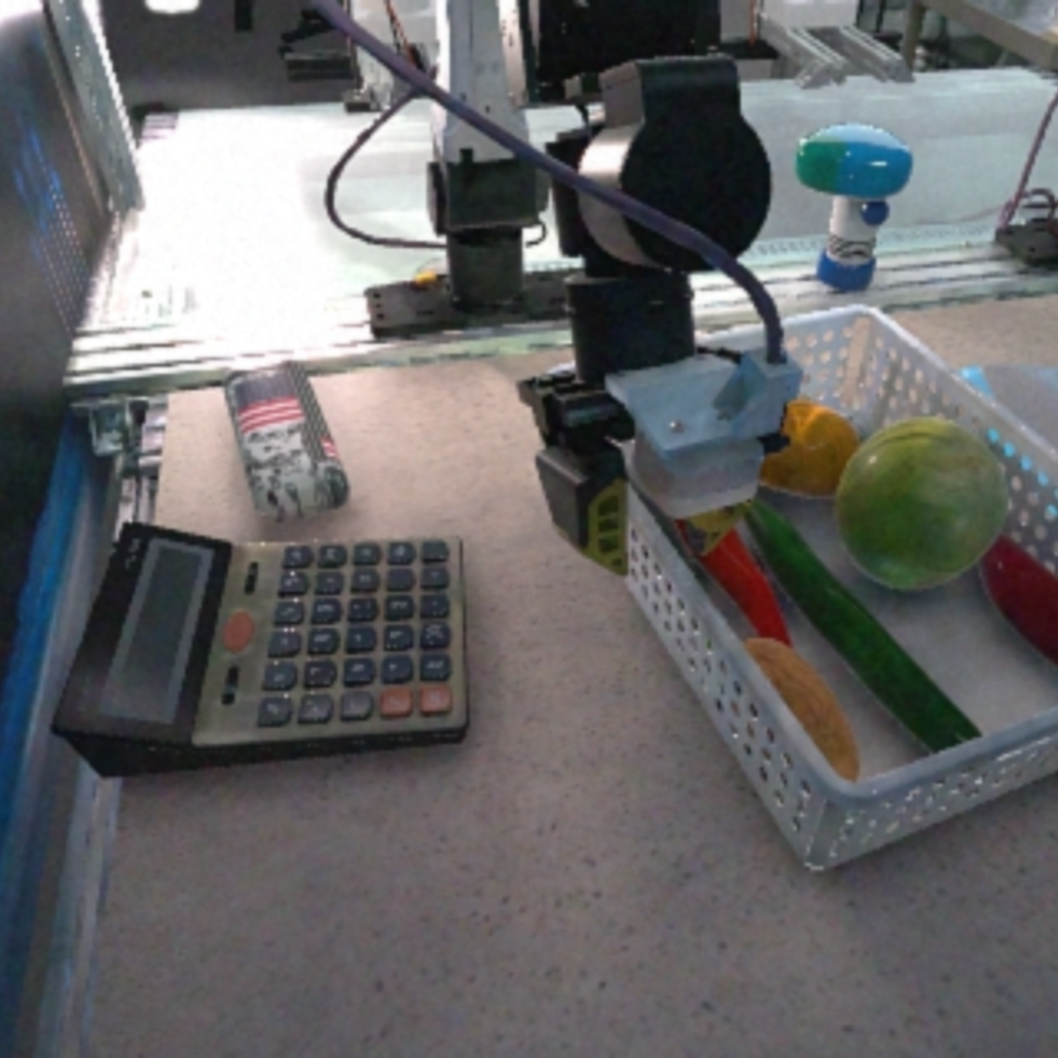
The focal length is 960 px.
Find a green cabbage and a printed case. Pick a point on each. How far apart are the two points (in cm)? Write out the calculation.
Green cabbage: pixel (897, 504), depth ≈ 53.0 cm
Printed case: pixel (292, 467), depth ≈ 60.2 cm
Offset in the image plane ≈ 36.0 cm
Depth offset = 60.2 − 53.0 = 7.2 cm
Distance = √(offset in the image plane² + depth offset²) = √(36.0² + 7.2²) = 36.7 cm
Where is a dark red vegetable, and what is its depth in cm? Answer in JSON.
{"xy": [1046, 633], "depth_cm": 52.3}
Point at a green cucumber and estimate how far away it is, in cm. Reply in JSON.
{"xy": [808, 600], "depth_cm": 54.0}
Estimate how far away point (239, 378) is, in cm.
67.6
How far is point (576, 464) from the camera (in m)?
0.431
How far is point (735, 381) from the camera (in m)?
0.379
